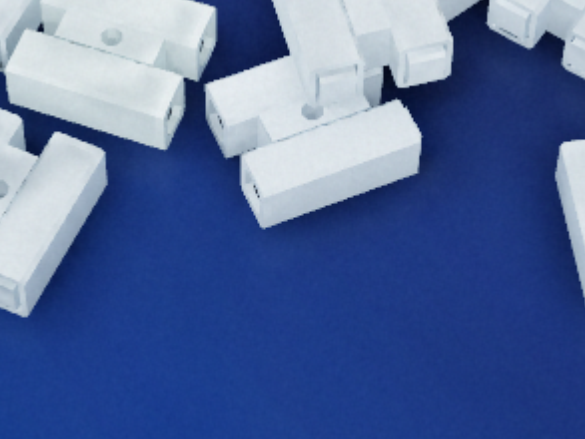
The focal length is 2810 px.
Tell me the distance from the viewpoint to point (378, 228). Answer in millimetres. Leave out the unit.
331
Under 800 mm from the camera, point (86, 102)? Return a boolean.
True
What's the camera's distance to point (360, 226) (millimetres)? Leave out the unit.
331
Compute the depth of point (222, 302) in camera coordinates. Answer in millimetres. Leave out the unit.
325
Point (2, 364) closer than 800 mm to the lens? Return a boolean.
True
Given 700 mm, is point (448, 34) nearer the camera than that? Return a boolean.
True
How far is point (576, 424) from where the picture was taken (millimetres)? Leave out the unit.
317
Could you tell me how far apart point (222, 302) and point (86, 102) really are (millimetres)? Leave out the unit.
30
